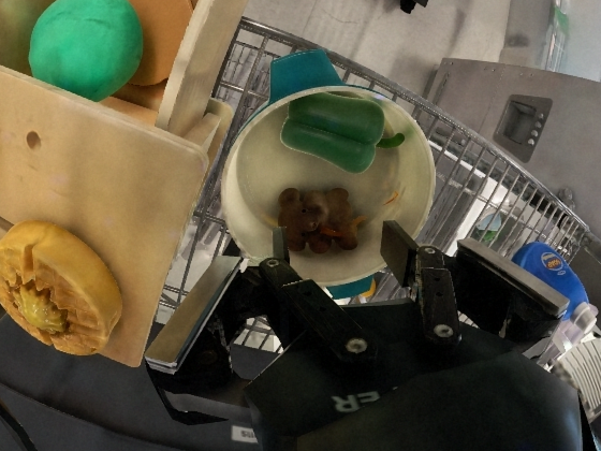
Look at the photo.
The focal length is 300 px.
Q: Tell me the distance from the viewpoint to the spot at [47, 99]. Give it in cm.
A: approximately 7.7 centimetres
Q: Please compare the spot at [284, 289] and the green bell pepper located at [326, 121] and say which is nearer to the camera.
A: the spot at [284, 289]
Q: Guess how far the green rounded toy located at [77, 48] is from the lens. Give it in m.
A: approximately 0.087 metres
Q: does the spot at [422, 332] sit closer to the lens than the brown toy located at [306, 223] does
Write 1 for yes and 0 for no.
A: 1
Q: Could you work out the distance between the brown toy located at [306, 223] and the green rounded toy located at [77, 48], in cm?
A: approximately 16.7 centimetres
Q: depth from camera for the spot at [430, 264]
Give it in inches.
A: approximately 4.6 inches
